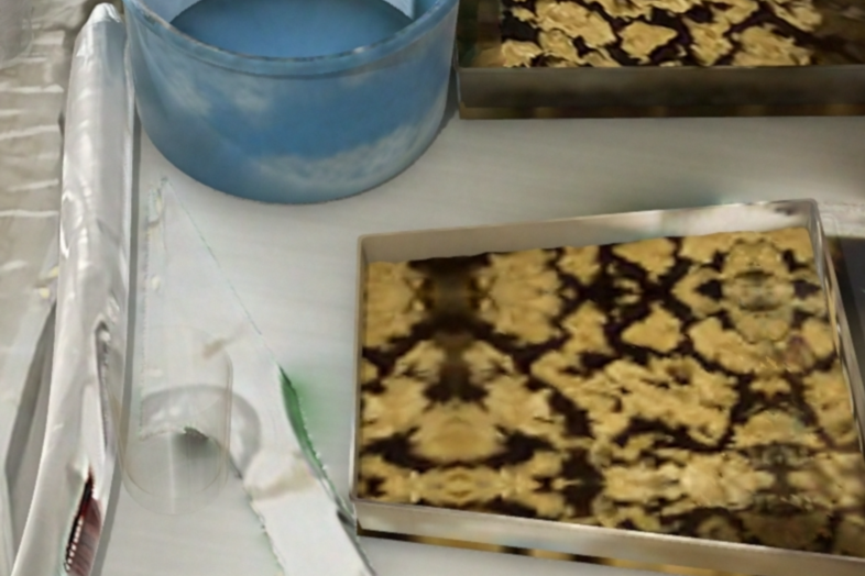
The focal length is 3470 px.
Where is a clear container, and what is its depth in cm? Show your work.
Pixel: (173, 452)
Edges: (168, 324), (168, 515)
Span in pixels = 515 - 324 = 191 px
Real span ~ 12.7 cm
Depth = focal length * real span / span in pixels = 3470 * 12.7 / 191 = 230.7 cm
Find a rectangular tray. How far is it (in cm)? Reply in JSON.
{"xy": [612, 367], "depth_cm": 232.7}
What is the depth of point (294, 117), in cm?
235.8
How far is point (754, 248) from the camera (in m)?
2.40
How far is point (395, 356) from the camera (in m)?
2.33
